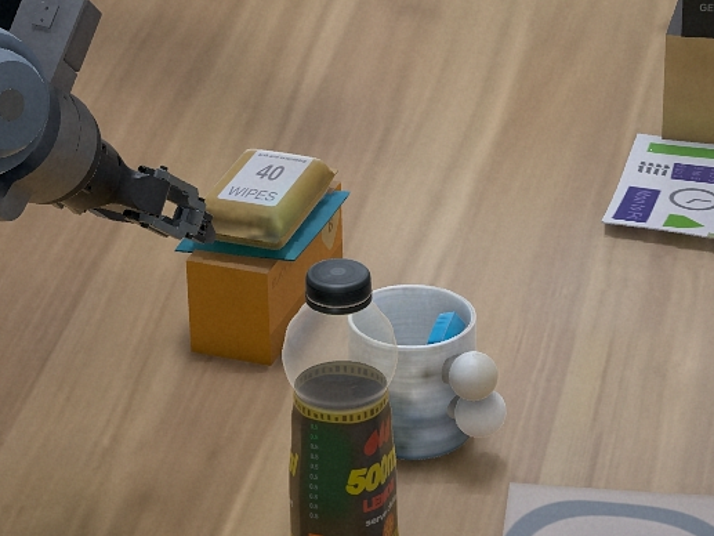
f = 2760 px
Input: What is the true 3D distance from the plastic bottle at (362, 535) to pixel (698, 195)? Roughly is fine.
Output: 62 cm.
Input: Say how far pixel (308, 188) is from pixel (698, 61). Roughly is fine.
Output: 42 cm.
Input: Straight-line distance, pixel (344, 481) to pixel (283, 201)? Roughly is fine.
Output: 35 cm.
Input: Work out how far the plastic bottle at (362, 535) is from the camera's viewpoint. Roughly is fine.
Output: 175 cm.
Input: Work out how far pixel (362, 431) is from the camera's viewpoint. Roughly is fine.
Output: 172 cm.
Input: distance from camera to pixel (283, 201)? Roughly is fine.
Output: 203 cm.
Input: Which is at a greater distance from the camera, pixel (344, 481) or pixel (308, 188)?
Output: Pixel (308, 188).
